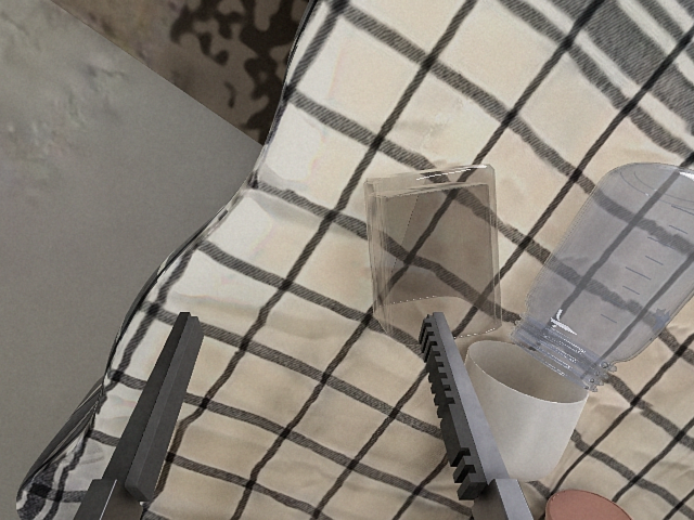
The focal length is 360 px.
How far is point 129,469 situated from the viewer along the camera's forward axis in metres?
0.09

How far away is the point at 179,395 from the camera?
0.355ft

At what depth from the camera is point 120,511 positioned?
81mm

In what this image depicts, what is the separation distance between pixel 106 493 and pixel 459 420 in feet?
0.29

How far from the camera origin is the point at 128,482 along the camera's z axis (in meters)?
0.08

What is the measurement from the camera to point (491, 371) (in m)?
0.27

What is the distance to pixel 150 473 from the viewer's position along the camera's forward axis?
8.9cm

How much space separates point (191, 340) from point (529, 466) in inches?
8.12

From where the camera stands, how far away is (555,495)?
12.10 inches

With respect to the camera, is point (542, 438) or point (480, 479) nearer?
point (480, 479)

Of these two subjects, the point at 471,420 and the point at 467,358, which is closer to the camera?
the point at 471,420

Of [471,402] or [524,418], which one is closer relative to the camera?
[471,402]

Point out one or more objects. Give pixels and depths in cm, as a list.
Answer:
- clear plastic bottle (655, 218): 19.5 cm
- clear cup (444, 212): 17.3 cm

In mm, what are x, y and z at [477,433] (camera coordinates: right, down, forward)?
(34, 46, 97)

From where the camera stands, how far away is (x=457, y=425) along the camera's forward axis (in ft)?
0.33

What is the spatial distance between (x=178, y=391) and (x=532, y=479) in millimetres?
216

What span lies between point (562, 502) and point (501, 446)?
0.483ft

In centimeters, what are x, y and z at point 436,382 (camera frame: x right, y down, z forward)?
(2.8, 3.9, 11.5)
